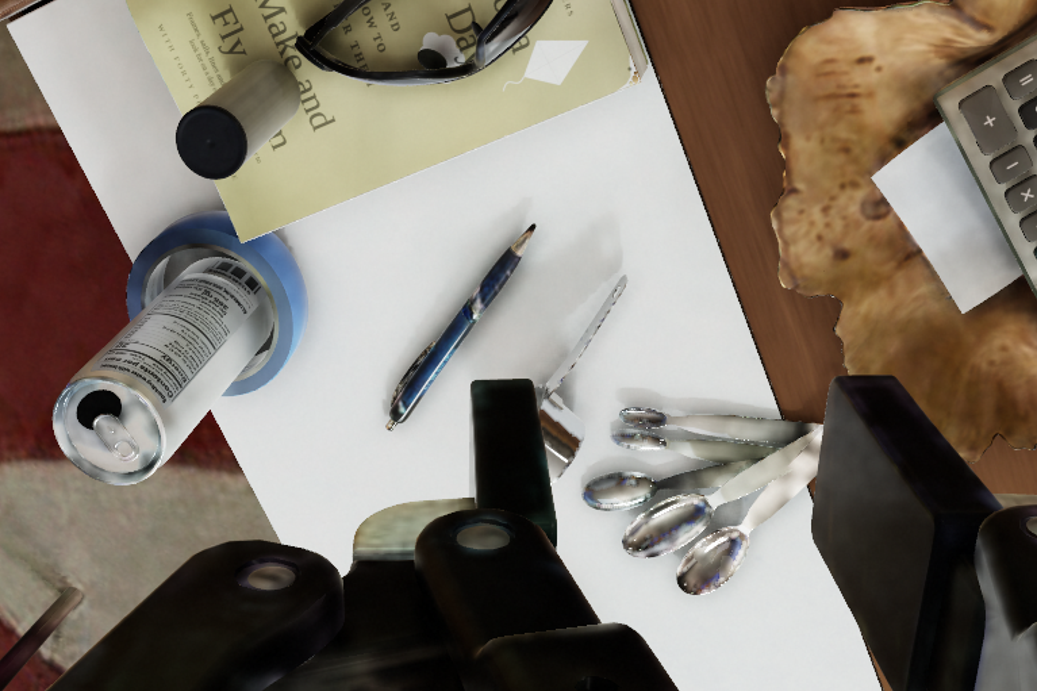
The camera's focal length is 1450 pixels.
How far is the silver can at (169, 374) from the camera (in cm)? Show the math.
True size ≈ 5.5 cm
Endpoints: (123, 328), (206, 412)
Apparent size = √((206 - 123)² + (412 - 328)²) = 118 px
Distance from the camera = focal length · true size / apparent size = 1450 · 5.5 / 118 = 67.6 cm
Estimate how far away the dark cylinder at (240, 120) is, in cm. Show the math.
True size ≈ 3.0 cm
Endpoints: (213, 92), (263, 144)
Apparent size = √((263 - 213)² + (144 - 92)²) = 72 px
Distance from the camera = focal length · true size / apparent size = 1450 · 3.0 / 72 = 60.4 cm
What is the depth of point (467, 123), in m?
0.659
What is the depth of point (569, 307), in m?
0.729
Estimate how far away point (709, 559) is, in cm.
77.7
